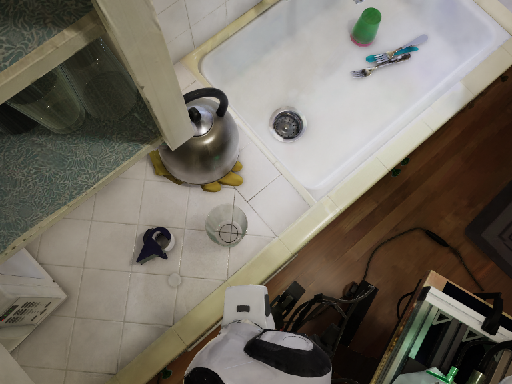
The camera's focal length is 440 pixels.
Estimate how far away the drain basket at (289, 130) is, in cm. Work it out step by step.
Real size ≈ 7.8 cm
Opposite edges: (274, 125), (299, 125)
Size in the image = 299 - 274 = 25 px
Distance = focal length * real size / size in the image = 440 * 7.8 / 25 = 137.3 cm
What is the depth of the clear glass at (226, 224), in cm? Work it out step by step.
Real size ≈ 8.7 cm
Opposite edges: (211, 209), (241, 239)
Size in the image = sqrt((241 - 211)^2 + (239 - 209)^2) = 42 px
Distance = focal length * real size / size in the image = 440 * 8.7 / 42 = 91.1 cm
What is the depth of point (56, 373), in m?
0.939
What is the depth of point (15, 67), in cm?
38.3
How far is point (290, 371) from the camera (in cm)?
51.2
